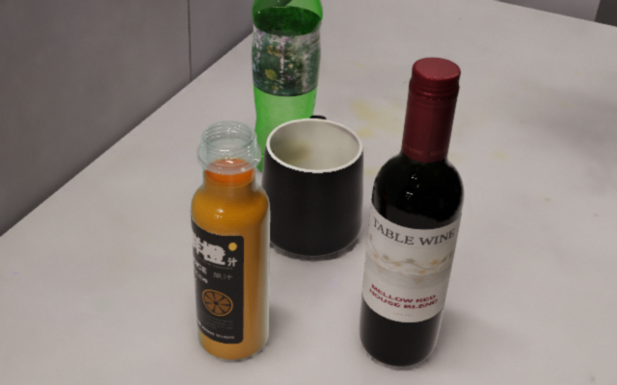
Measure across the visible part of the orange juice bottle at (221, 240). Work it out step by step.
Actual span ≈ 5.3 cm
Opposite edges: (192, 240), (269, 240)
Apparent span = 269 - 192 = 77 px
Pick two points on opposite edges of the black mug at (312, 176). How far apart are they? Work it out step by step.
Actual span ≈ 12.4 cm
Opposite edges: (312, 115), (312, 256)
Apparent span = 256 - 115 = 141 px
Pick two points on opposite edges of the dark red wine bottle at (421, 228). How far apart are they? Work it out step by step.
Actual span ≈ 5.9 cm
Opposite edges: (369, 222), (457, 233)
Apparent span = √((457 - 369)² + (233 - 222)²) = 89 px
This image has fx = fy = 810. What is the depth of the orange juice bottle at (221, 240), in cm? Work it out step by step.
Distance = focal length · actual span / apparent span = 810 · 5.3 / 77 = 55.8 cm
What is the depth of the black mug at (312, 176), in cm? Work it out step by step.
Distance = focal length · actual span / apparent span = 810 · 12.4 / 141 = 71.2 cm
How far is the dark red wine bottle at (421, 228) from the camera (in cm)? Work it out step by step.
Distance = focal length · actual span / apparent span = 810 · 5.9 / 89 = 53.7 cm
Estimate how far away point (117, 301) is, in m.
0.65
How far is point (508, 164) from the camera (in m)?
0.83
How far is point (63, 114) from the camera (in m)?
0.74
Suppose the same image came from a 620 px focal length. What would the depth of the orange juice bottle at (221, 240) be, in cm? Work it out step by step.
Distance = focal length · actual span / apparent span = 620 · 5.3 / 77 = 42.7 cm
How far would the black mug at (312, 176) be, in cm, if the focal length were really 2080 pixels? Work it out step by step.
Distance = focal length · actual span / apparent span = 2080 · 12.4 / 141 = 182.9 cm
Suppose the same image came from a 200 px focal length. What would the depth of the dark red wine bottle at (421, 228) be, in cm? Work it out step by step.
Distance = focal length · actual span / apparent span = 200 · 5.9 / 89 = 13.3 cm
